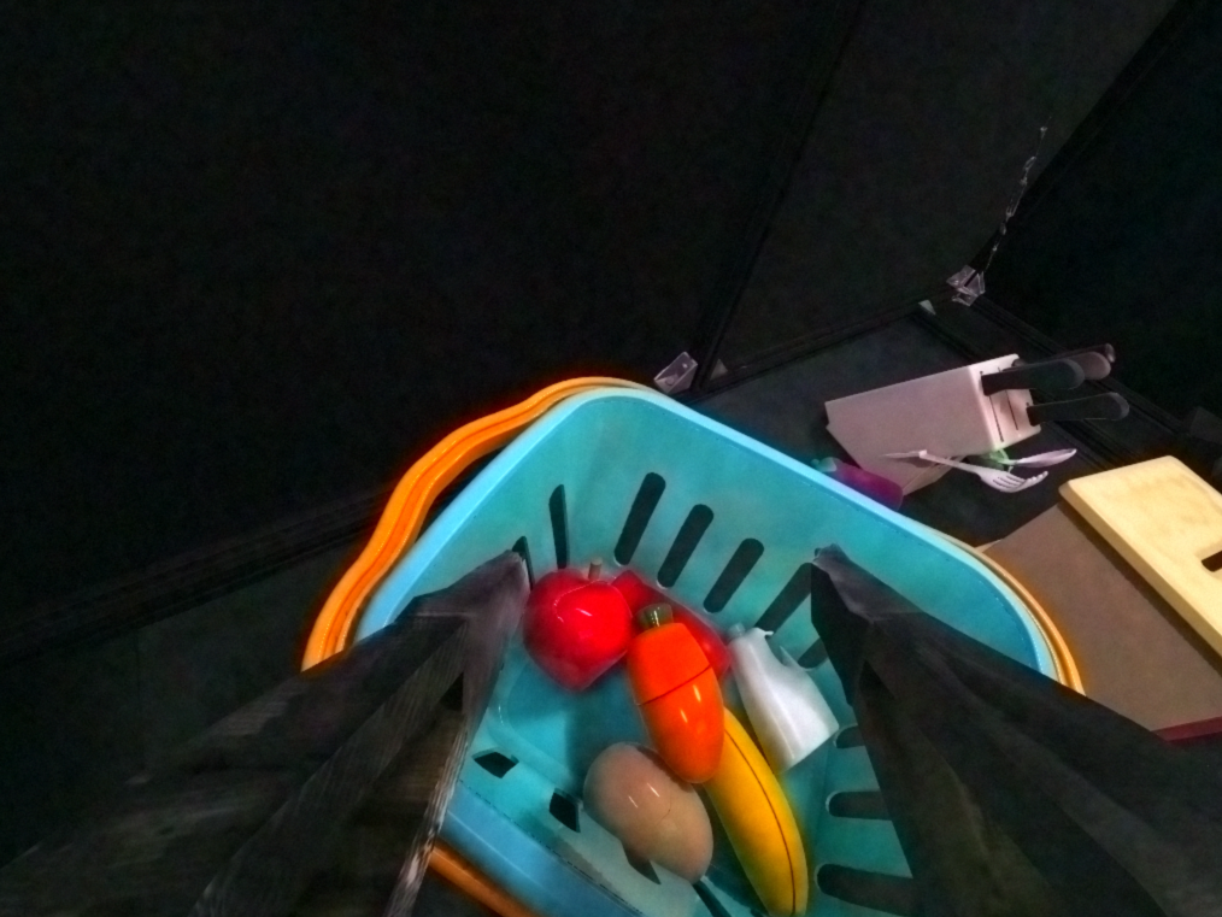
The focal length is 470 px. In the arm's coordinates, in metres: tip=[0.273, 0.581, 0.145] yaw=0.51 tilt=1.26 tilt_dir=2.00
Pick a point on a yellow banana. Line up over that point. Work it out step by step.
Yellow banana: at (770, 833)
Going straight down, the gripper lands at: (573, 738)
Error right in the picture ≈ 0.088 m
Error up in the picture ≈ -0.037 m
Picture right, in the arm's axes = (cos(yaw), sin(yaw)) = (cos(0.51), sin(0.51)) = (0.873, 0.488)
Picture up, in the arm's axes = (-sin(yaw), cos(yaw)) = (-0.488, 0.873)
Move = error right × picture right + error up × picture up = 0.088 × (0.873, 0.488) + (-0.037) × (-0.488, 0.873) = (0.095, 0.011) m
Goal = tip + move = (0.273, 0.581) + (0.095, 0.011) = (0.368, 0.592) m
Length of the move = √(0.095² + 0.011²) = 0.096 m
Already lined up (within 0.02 m)? 0.096 ≥ 0.02, so no
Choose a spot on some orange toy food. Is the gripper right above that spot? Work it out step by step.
Orange toy food: at (668, 674)
Going straight down, the gripper lands at: (573, 738)
Error right in the picture ≈ 0.035 m
Error up in the picture ≈ 0.017 m
Picture right, in the arm's axes = (cos(yaw), sin(yaw)) = (cos(0.51), sin(0.51)) = (0.873, 0.488)
Picture up, in the arm's axes = (-sin(yaw), cos(yaw)) = (-0.488, 0.873)
Move = error right × picture right + error up × picture up = 0.035 × (0.873, 0.488) + 0.017 × (-0.488, 0.873) = (0.022, 0.032) m
Goal = tip + move = (0.273, 0.581) + (0.022, 0.032) = (0.295, 0.613) m
Length of the move = √(0.022² + 0.032²) = 0.039 m
Lined up (within 0.02 m)? 0.039 ≥ 0.02, so no
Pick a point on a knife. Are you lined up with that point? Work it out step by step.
Knife: at (1051, 412)
Going straight down, the gripper lands at: (573, 738)
Error right in the picture ≈ 0.309 m
Error up in the picture ≈ 0.192 m
Picture right, in the arm's axes = (cos(yaw), sin(yaw)) = (cos(0.51), sin(0.51)) = (0.873, 0.488)
Picture up, in the arm's axes = (-sin(yaw), cos(yaw)) = (-0.488, 0.873)
Move = error right × picture right + error up × picture up = 0.309 × (0.873, 0.488) + 0.192 × (-0.488, 0.873) = (0.176, 0.318) m
Goal = tip + move = (0.273, 0.581) + (0.176, 0.318) = (0.449, 0.899) m
Length of the move = √(0.176² + 0.318²) = 0.363 m
Lined up (within 0.02 m)? 0.363 ≥ 0.02, so no
